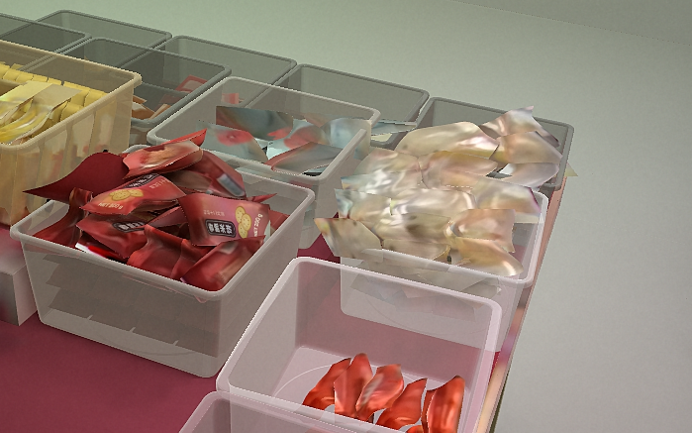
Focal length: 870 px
- Along the viewing direction, how far away is the yellow snack packet at x=41, y=114, in mm?
- about 1148 mm
- Give me the range from the camera to the red snack pack at x=168, y=215. [mm]
- about 1088 mm
- camera to the spot at x=417, y=254 distance pls
[mm]
- about 1297 mm
- Please verify whether the lens is less than 2600 mm from the small red snack sachet at x=407, y=406. Write 1 for yes and 0 for no.
- 1
- Identify the one closer to the camera: the spot at x=8, y=109 or the cream snack packet at x=374, y=204.
- the spot at x=8, y=109
- Could you work out the distance between the cream snack packet at x=374, y=204 and the yellow snack packet at x=41, y=114, in mm?
- about 491 mm
- Is the spot at x=15, y=73 further back in the scene than the spot at x=90, y=158? Write 1 for yes and 0 for no.
- 1
